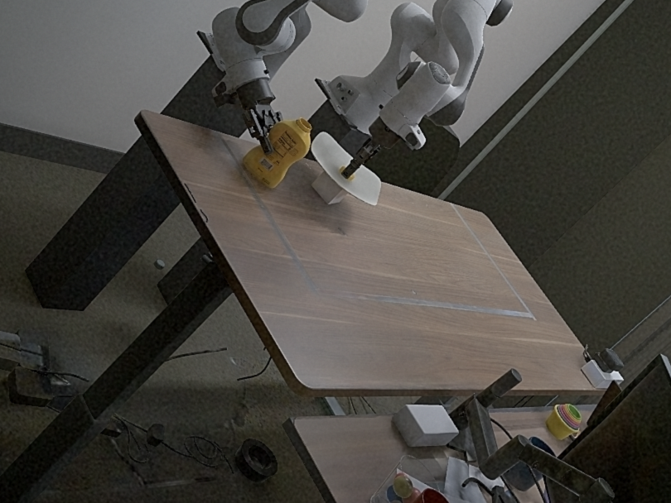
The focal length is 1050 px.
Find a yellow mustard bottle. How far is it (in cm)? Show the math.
Position in the image: (294, 137)
Edges: (254, 177), (308, 121)
Size in pixels = √((308 − 254)² + (177 − 121)²) = 78 px
True size ≈ 17.4 cm
Depth = focal length × true size ÷ size in pixels = 1050 × 17.4 ÷ 78 = 234.2 cm
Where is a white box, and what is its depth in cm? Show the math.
Position in the image: (422, 428)
Edges: (425, 405), (425, 445)
Size in pixels = 445 − 405 = 40 px
True size ≈ 8.4 cm
Depth = focal length × true size ÷ size in pixels = 1050 × 8.4 ÷ 40 = 220.5 cm
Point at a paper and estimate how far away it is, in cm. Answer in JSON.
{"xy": [456, 466], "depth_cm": 219.8}
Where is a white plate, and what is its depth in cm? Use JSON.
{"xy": [364, 189], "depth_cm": 260.3}
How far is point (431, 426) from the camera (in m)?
2.141
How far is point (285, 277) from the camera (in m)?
2.135
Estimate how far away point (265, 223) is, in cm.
224.4
